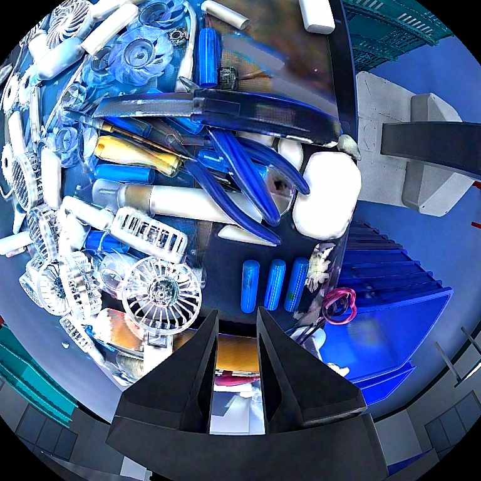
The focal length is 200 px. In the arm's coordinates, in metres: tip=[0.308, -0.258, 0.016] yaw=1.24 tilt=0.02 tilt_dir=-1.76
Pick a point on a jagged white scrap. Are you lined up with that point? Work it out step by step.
Jagged white scrap: at (317, 261)
Spot straight below the gripper: (239, 255)
Gap right in the picture: about 0.071 m
Gap up in the picture: about -0.002 m
Picture right, in the arm's axes = (cos(yaw), sin(yaw)) = (cos(1.24), sin(1.24)) = (0.325, 0.946)
Picture up, in the arm's axes = (-sin(yaw), cos(yaw)) = (-0.946, 0.325)
Move = gap right * picture right + gap up * picture up = 0.071 * (0.325, 0.946) + (-0.002) * (-0.946, 0.325) = (0.025, 0.067) m
New position = tip + move = (0.308, -0.258) + (0.025, 0.067) = (0.333, -0.191) m
Distance to move = sqrt(0.025^2 + 0.067^2) = 0.072 m
Lined up (within 0.02 m)? 0.072 >= 0.02, so no
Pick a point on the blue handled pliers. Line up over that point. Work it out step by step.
Blue handled pliers: at (247, 170)
Spot straight below the gripper: (239, 255)
Gap right in the picture: about 0.004 m
Gap up in the picture: about 0.075 m
Picture right, in the arm's axes = (cos(yaw), sin(yaw)) = (cos(1.24), sin(1.24)) = (0.325, 0.946)
Picture up, in the arm's axes = (-sin(yaw), cos(yaw)) = (-0.946, 0.325)
Move = gap right * picture right + gap up * picture up = 0.004 * (0.325, 0.946) + 0.075 * (-0.946, 0.325) = (-0.070, 0.028) m
New position = tip + move = (0.308, -0.258) + (-0.070, 0.028) = (0.238, -0.230) m
Distance to move = sqrt((-0.070)^2 + 0.028^2) = 0.075 m
Lined up to begin with (within 0.02 m)? 0.075 >= 0.02, so no
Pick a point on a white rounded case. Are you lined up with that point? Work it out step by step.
White rounded case: at (315, 219)
Spot straight below the gripper: (239, 255)
Gap right in the picture: about 0.061 m
Gap up in the picture: about 0.039 m
Picture right, in the arm's axes = (cos(yaw), sin(yaw)) = (cos(1.24), sin(1.24)) = (0.325, 0.946)
Picture up, in the arm's axes = (-sin(yaw), cos(yaw)) = (-0.946, 0.325)
Move = gap right * picture right + gap up * picture up = 0.061 * (0.325, 0.946) + 0.039 * (-0.946, 0.325) = (-0.017, 0.070) m
New position = tip + move = (0.308, -0.258) + (-0.017, 0.070) = (0.291, -0.188) m
Distance to move = sqrt((-0.017)^2 + 0.070^2) = 0.072 m
Lined up (within 0.02 m)? 0.072 >= 0.02, so no
